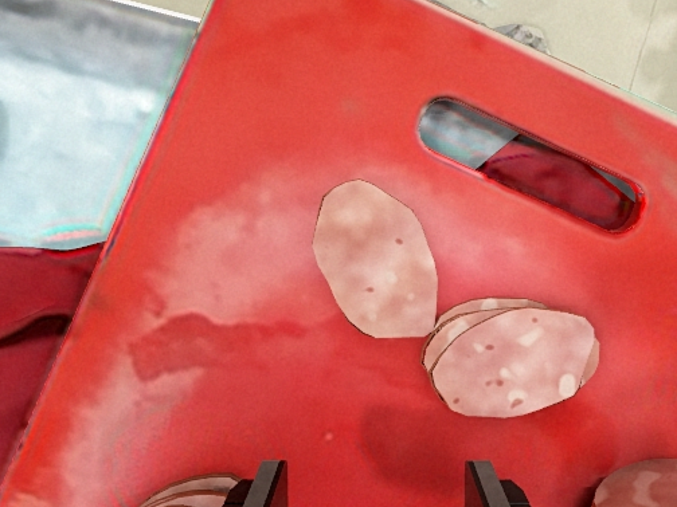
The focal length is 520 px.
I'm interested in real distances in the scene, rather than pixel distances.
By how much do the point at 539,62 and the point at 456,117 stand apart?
1.42 inches

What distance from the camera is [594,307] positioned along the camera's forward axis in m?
0.19

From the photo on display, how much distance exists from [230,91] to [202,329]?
8.9cm

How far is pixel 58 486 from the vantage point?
0.716 feet

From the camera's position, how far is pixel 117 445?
0.702ft

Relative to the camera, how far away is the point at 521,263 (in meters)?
0.19

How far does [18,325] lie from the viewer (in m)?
0.21

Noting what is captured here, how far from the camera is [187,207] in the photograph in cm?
19.7

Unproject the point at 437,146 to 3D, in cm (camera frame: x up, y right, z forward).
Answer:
(4.2, 3.9, 20.0)

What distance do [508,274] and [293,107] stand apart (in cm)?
10.0

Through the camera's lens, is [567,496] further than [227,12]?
Yes

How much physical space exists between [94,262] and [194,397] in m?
0.07

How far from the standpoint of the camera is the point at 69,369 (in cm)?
21.0

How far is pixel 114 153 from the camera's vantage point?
210 millimetres

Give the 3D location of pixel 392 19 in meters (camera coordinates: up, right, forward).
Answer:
(0.084, 0.020, 0.180)

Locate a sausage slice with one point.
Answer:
(388, 299)
